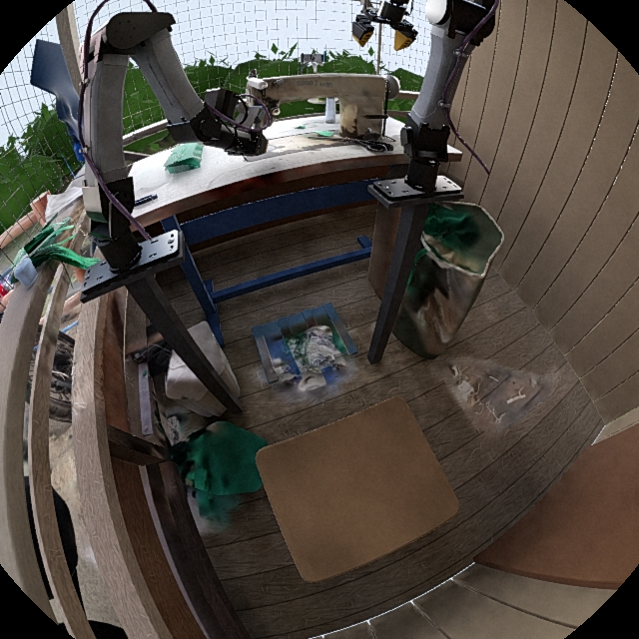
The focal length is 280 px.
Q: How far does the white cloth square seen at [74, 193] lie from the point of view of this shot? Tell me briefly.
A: Its depth is about 53.2 centimetres.
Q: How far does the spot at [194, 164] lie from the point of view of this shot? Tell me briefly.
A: Its depth is about 63.5 centimetres.
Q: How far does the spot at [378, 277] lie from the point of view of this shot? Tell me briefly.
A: Its depth is about 124.0 centimetres.
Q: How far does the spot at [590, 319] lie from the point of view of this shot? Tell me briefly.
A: Its depth is about 87.6 centimetres.
